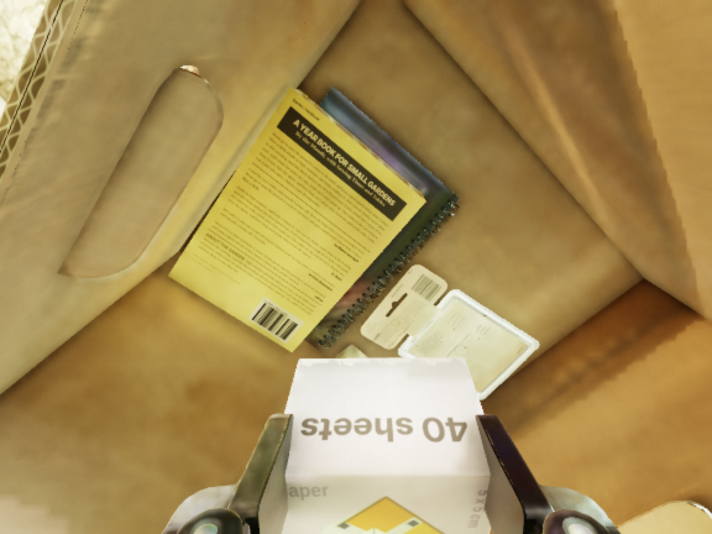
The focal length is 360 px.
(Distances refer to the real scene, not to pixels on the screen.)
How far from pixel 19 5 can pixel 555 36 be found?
15.79 inches

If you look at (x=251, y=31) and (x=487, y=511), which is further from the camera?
(x=251, y=31)

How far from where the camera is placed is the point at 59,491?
193mm

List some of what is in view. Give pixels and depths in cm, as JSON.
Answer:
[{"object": "yellow book", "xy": [247, 252], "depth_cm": 33.1}, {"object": "large blister pack", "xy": [439, 329], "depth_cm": 37.9}, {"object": "spiral notebook", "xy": [428, 213], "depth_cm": 34.0}]

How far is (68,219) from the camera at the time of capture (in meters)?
0.135

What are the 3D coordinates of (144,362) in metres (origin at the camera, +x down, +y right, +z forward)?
(0.070, -0.153, 0.272)

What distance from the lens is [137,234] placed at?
0.548 ft

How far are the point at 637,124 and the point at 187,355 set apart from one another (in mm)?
326

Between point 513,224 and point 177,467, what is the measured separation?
339 mm

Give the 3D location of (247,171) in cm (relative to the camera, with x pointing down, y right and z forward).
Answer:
(-7.8, -8.7, 30.1)

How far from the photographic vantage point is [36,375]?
22.2 centimetres

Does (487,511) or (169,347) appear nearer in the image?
(487,511)

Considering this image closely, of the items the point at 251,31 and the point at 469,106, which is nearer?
the point at 251,31

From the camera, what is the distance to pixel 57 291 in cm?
17.3

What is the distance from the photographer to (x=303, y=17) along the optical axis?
0.204 m

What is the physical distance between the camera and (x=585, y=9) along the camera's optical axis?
11.5 centimetres

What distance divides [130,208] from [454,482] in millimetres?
157

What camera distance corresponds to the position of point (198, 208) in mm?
324
